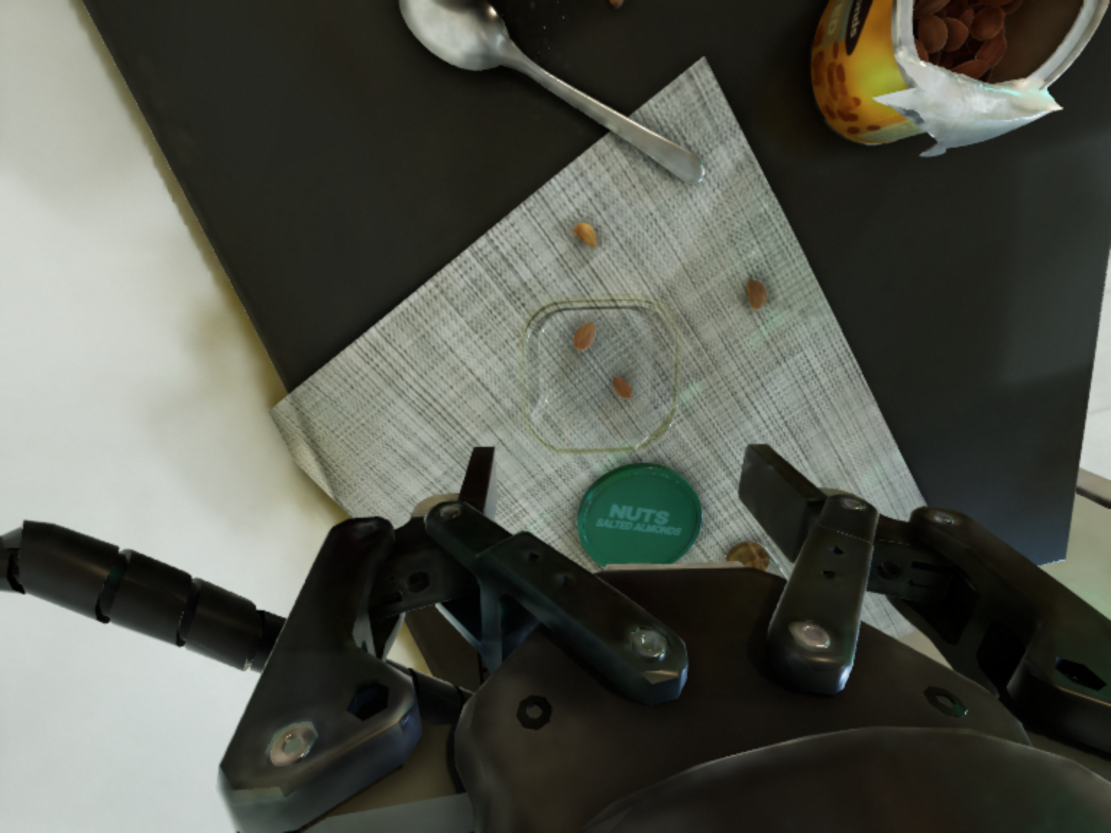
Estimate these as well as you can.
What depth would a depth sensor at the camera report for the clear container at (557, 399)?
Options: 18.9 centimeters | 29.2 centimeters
29.2 centimeters
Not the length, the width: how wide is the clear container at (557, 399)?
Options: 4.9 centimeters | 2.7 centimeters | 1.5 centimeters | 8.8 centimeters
8.8 centimeters
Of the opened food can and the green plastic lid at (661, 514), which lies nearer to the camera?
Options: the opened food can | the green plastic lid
the opened food can
